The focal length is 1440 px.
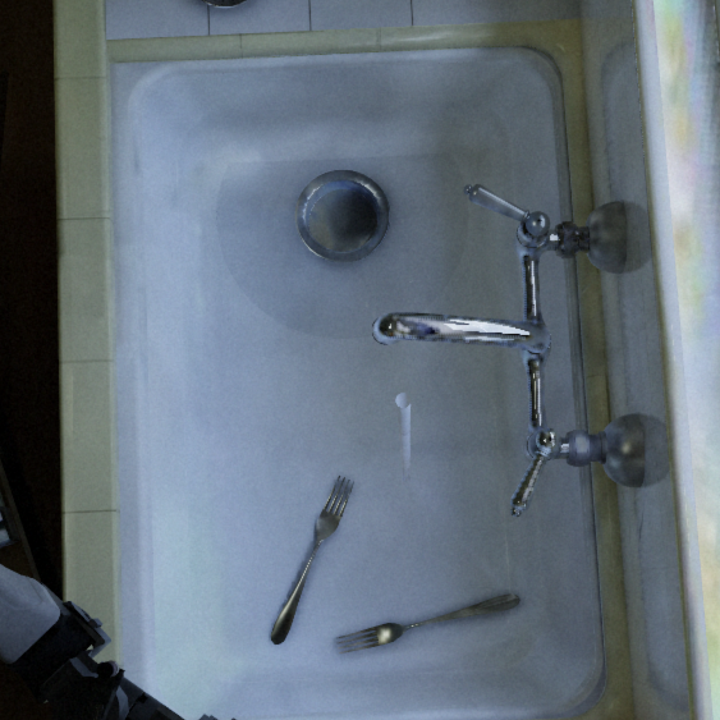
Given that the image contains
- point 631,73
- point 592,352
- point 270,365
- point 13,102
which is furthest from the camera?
point 13,102

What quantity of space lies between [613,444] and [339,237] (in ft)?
1.73

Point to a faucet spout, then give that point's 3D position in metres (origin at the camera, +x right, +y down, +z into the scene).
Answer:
(530, 335), at (0.157, -0.022, 1.327)

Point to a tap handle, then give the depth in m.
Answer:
(481, 196), 1.327 m

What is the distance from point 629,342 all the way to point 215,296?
533 mm

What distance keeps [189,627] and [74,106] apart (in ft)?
1.89

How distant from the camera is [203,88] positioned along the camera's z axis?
162.1 cm

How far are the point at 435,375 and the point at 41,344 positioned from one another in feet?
3.22

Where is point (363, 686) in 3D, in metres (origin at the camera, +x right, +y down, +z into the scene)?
(0.004, 0.350, 1.543)

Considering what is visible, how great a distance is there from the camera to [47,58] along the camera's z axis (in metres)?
2.51

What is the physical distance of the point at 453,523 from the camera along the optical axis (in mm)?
1641

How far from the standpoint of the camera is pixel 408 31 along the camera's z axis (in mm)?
1556

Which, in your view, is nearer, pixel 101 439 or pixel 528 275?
pixel 528 275

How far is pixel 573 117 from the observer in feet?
5.07

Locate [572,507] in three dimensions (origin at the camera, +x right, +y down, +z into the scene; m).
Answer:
(0.226, 0.157, 1.530)

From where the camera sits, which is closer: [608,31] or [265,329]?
[608,31]

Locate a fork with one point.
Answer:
[386, 634]

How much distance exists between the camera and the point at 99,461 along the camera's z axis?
1.47m

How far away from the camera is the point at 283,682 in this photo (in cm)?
156.5

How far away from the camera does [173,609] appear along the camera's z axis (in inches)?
60.64
